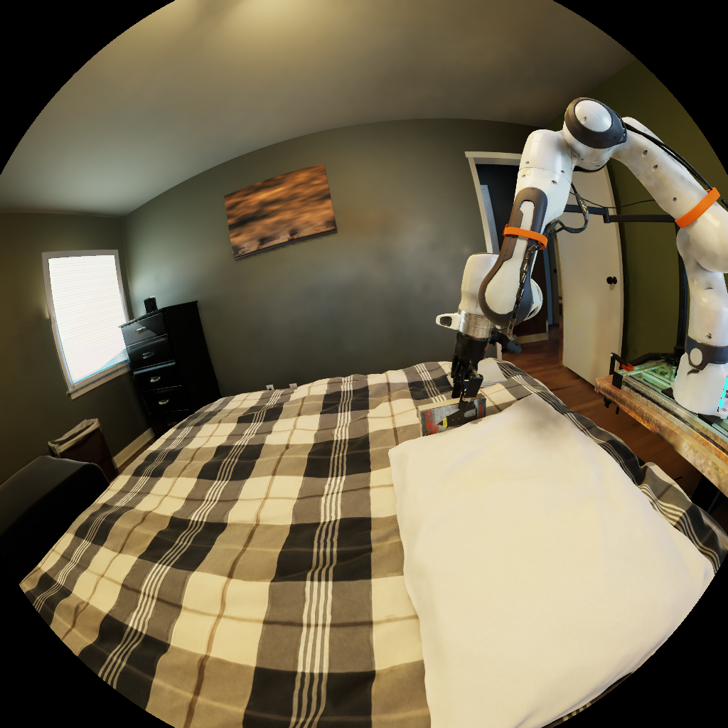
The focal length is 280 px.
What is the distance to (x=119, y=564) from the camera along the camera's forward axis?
0.311 m

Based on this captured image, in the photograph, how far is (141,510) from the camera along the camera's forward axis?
49.2 centimetres

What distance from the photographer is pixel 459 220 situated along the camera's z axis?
1.996 metres

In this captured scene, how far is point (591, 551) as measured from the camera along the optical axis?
201 mm

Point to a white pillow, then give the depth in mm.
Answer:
(522, 544), 265 mm

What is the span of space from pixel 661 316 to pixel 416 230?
1960 millimetres

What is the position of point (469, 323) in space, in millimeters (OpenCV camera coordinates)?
(219, -84, 556)

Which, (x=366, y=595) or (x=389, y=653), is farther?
(x=366, y=595)

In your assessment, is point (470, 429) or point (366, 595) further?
point (470, 429)

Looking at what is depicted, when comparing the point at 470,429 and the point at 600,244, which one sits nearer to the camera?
the point at 470,429

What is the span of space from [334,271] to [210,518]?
197.5cm

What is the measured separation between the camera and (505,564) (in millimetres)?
248

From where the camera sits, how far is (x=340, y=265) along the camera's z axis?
2.134 metres

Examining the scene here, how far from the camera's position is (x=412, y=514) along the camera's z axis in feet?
1.349

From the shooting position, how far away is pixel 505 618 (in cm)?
18.0

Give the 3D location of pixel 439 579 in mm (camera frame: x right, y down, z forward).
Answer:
(94, 269, 274)

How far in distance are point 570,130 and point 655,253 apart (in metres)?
1.737

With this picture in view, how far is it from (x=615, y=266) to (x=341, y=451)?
2.087 metres
